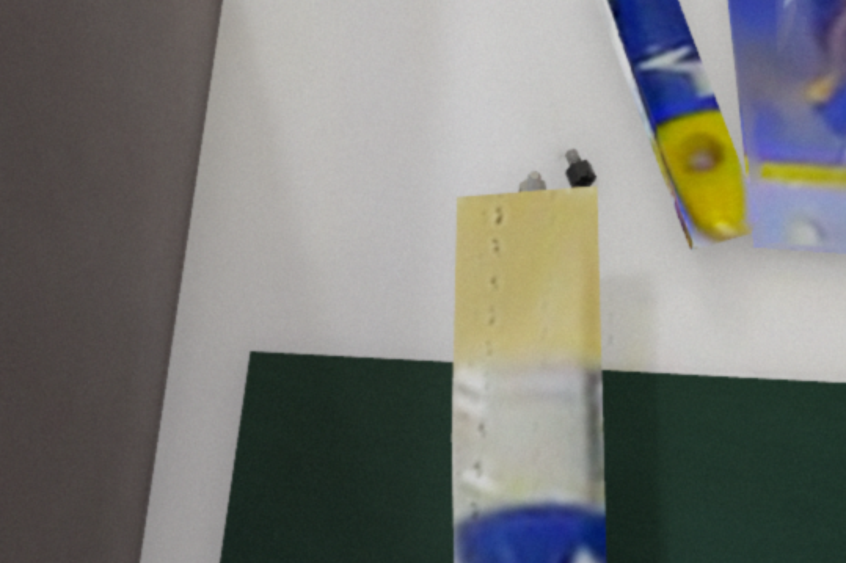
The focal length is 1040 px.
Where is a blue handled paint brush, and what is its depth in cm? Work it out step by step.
Pixel: (534, 281)
Edge pixels: (452, 470), (604, 467)
Apparent size = sqrt((604 - 452)^2 + (470 - 467)^2) = 152 px
True size ≈ 2.8 cm
Distance = focal length * true size / apparent size = 1040 * 2.8 / 152 = 19.2 cm
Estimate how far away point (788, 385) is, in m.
0.249
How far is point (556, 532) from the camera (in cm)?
18.3
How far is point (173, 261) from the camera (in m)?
0.257
